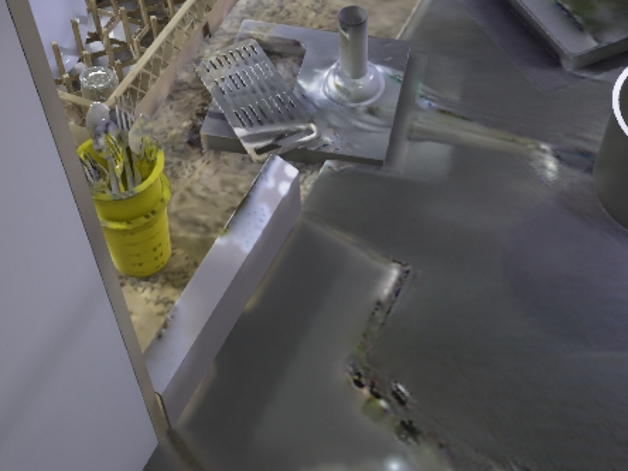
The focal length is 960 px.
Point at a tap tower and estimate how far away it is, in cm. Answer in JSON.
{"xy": [359, 82], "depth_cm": 149.0}
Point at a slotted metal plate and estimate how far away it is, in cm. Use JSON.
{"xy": [245, 99], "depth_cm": 150.0}
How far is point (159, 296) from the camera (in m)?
1.330
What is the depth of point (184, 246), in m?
1.380
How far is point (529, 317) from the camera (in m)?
1.289
